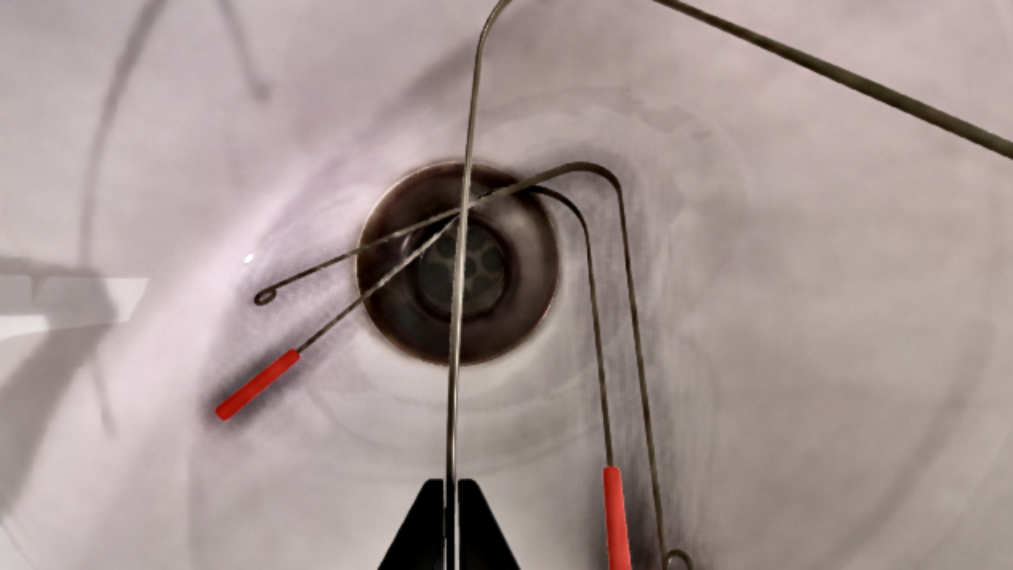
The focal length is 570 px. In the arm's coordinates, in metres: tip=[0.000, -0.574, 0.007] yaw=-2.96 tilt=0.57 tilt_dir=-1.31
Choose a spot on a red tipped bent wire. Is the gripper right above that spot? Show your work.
Red tipped bent wire: at (618, 546)
Going straight down, the gripper lands at: (467, 436)
Error right in the image ≈ 0.041 m
Error up in the image ≈ -0.023 m
Image right, in the arm's axes = (cos(yaw), sin(yaw)) = (cos(-2.96), sin(-2.96)) = (-0.984, -0.181)
Image up, in the arm's axes = (-sin(yaw), cos(yaw)) = (0.181, -0.984)
Move = error right × image right + error up × image up = 0.041 × (-0.984, -0.181) + (-0.023) × (0.181, -0.984) = (-0.045, 0.015) m
New position = tip + move = (0.000, -0.574) + (-0.045, 0.015) = (-0.045, -0.559) m
Length of the move = √((-0.045)² + 0.015²) = 0.047 m
Lined up (within 0.02 m)? 0.047 ≥ 0.02, so no
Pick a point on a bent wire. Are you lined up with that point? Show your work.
Bent wire: at (616, 184)
Going straight down, the gripper lands at: (467, 436)
Error right in the image ≈ 0.051 m
Error up in the image ≈ 0.084 m
Image right, in the arm's axes = (cos(yaw), sin(yaw)) = (cos(-2.96), sin(-2.96)) = (-0.984, -0.181)
Image up, in the arm's axes = (-sin(yaw), cos(yaw)) = (0.181, -0.984)
Move = error right × image right + error up × image up = 0.051 × (-0.984, -0.181) + 0.084 × (0.181, -0.984) = (-0.035, -0.092) m
New position = tip + move = (0.000, -0.574) + (-0.035, -0.092) = (-0.035, -0.666) m
Length of the move = √((-0.035)² + (-0.092)²) = 0.098 m
Lined up (within 0.02 m)? 0.098 ≥ 0.02, so no
